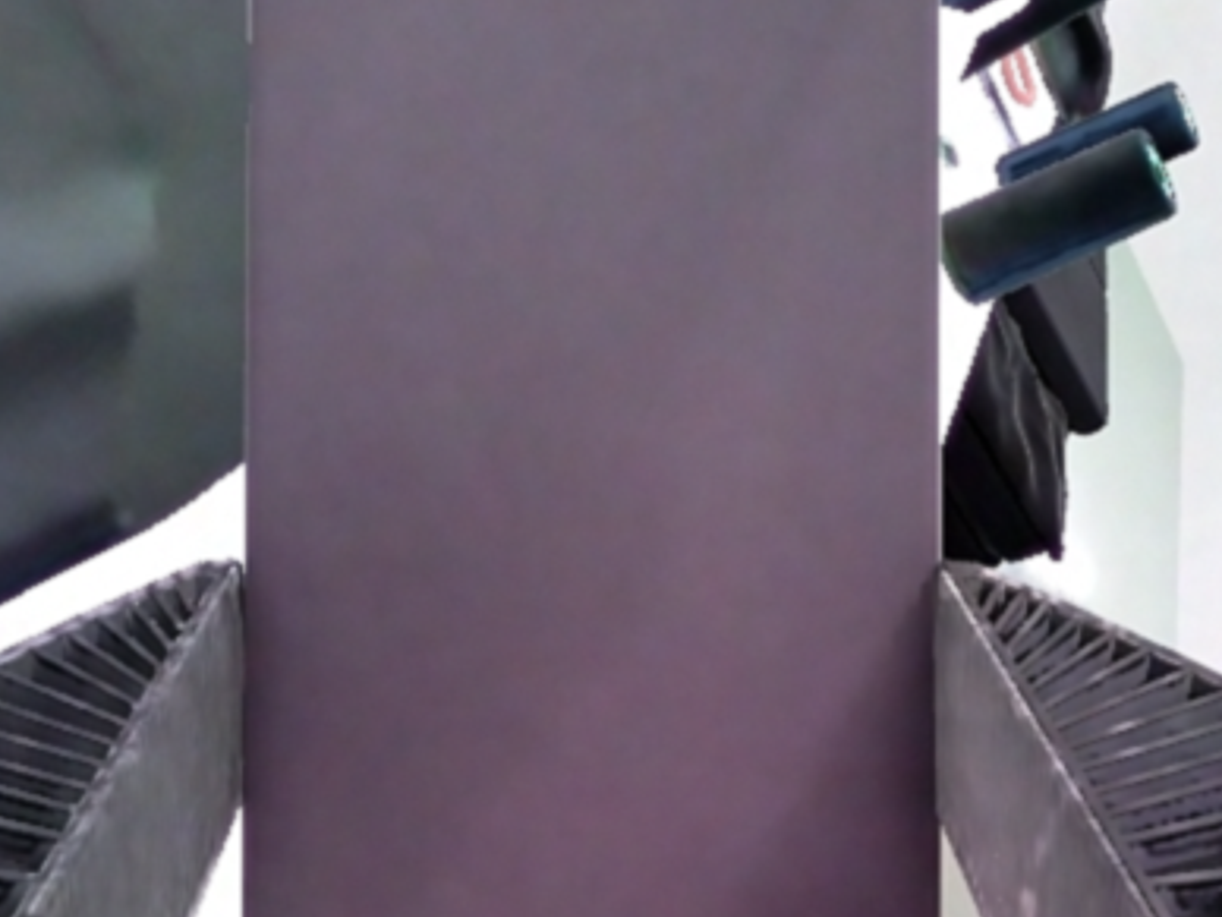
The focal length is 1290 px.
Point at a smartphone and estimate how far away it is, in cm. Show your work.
Location: (473, 688)
Edge pixels: (243, 527), (941, 527)
Size in the image = 941 − 243 = 698 px
Actual size ≈ 7.7 cm
Distance = focal length × actual size / size in the image = 1290 × 7.7 / 698 = 14.2 cm
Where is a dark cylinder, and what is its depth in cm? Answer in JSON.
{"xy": [1075, 206], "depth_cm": 65.9}
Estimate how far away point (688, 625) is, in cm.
14.2
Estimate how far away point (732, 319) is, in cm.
14.2
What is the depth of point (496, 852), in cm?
14.2
